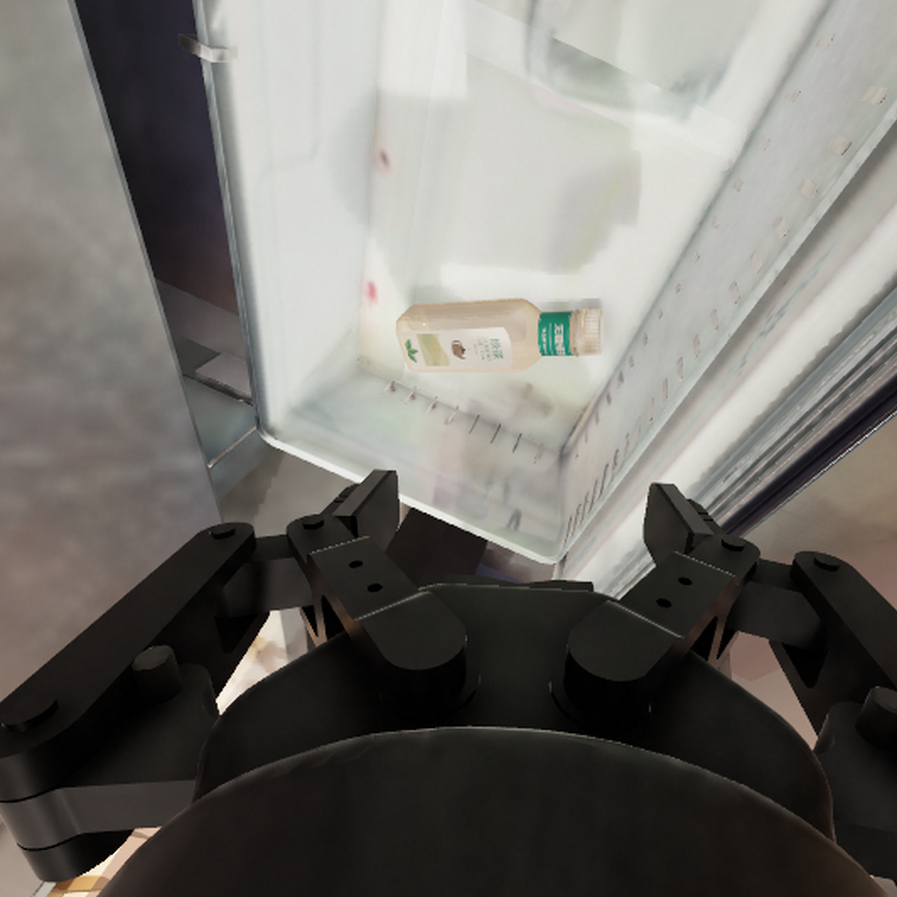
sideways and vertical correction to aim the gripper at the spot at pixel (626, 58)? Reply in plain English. You point straight at the spot at pixel (626, 58) after moving 6.5 centimetres to the right and 22.0 centimetres up.
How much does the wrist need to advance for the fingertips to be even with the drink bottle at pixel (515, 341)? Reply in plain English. The axial distance from the jaws to the drink bottle at pixel (515, 341) is 27.4 centimetres.
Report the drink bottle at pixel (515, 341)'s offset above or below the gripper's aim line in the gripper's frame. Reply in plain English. To line the gripper up with the drink bottle at pixel (515, 341) in its own frame, it must move 3.1 centimetres up.
